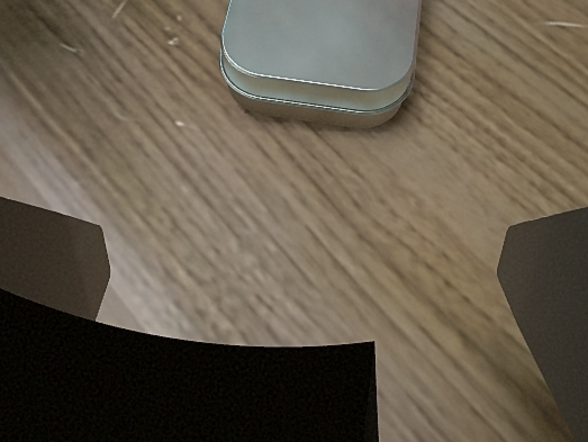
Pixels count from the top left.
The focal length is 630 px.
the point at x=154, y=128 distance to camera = 0.20 m
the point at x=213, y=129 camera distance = 0.20 m
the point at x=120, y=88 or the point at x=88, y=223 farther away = the point at x=120, y=88
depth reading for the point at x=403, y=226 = 0.19 m
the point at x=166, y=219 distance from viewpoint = 0.19 m
